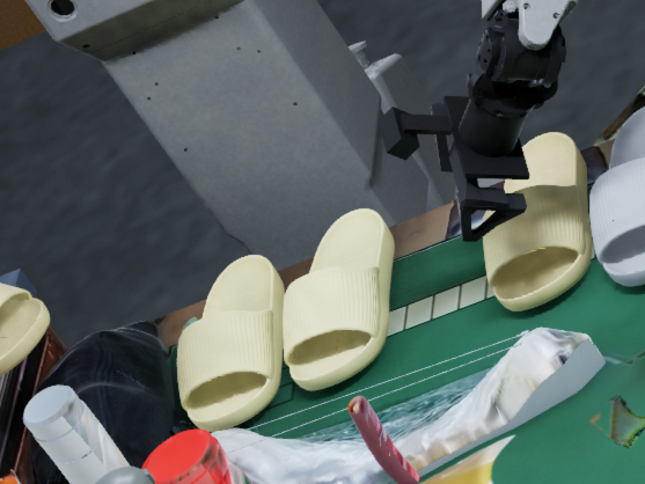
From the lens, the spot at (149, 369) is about 4.5 metres away.
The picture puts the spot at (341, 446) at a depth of 4.2 metres.
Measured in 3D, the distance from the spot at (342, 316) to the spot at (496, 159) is 0.3 metres.
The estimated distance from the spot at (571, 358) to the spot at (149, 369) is 0.6 metres.
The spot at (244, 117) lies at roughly 4.6 metres from the camera.
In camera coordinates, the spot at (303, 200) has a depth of 4.7 metres.
